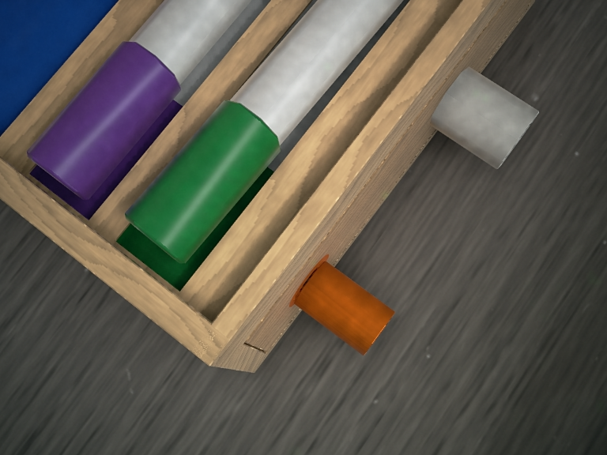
**camera to the green marker at pixel (227, 152) distance pls
In cm, please. Digits only.**
16.9

**The surface at (593, 412) or the surface at (160, 231), farther from camera?**
surface at (593, 412)

**Please identify which of the rod at pixel (337, 308) and the purple-capped marker at pixel (82, 140) is nearest the camera.**
purple-capped marker

**From the rod at pixel (337, 308), how far is the green marker at pixel (227, 152) (cm)? Digits only.**
6.1

**What's the z-distance of the surface at (396, 339) from the camera (cm)? Digits only.**
23.7

**how far is it the purple-capped marker at pixel (82, 140) to the surface at (284, 394)
In cm, please. Digits only.**
11.2

